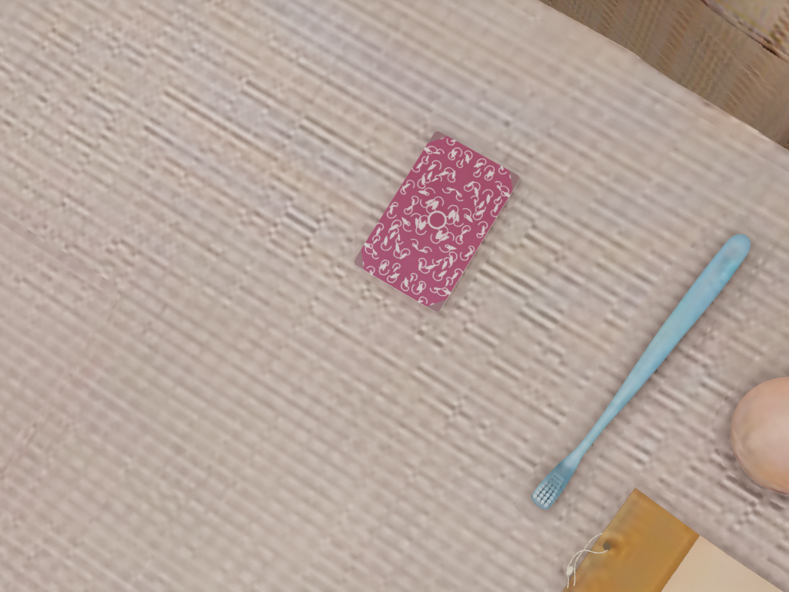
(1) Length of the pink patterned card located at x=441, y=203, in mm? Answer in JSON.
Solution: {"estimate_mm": 95}
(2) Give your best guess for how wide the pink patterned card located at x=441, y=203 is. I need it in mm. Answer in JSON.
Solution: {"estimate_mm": 58}
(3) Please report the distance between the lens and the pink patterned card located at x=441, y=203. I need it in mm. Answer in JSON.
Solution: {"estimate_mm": 610}
